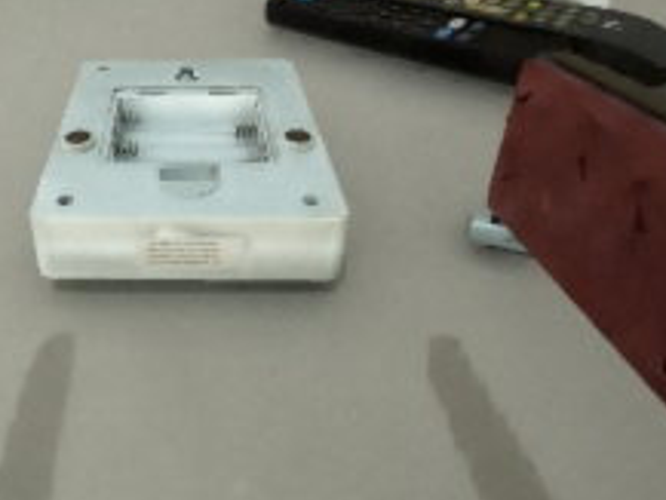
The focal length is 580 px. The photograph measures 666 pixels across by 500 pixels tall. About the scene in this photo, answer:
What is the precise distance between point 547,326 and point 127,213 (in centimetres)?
11.1

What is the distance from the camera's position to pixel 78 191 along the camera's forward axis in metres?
0.141

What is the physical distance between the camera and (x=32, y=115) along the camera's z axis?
0.711 ft

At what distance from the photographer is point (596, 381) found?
16.5 cm

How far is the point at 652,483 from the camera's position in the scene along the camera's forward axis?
0.148m

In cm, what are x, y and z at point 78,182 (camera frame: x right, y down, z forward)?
(-6.8, -1.8, 14.3)

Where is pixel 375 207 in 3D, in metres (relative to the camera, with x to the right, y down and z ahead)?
(0.011, -0.016, 0.204)

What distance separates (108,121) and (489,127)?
155mm

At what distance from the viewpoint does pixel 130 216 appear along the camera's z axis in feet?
0.449

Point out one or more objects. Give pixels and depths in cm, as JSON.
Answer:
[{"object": "small black remote", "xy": [388, 29], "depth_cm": 28.2}, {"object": "large black remote", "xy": [633, 56], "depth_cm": 28.4}]

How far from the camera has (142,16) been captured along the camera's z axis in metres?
0.315

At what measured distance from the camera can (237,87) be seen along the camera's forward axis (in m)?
0.199

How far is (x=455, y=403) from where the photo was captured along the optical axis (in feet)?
0.498
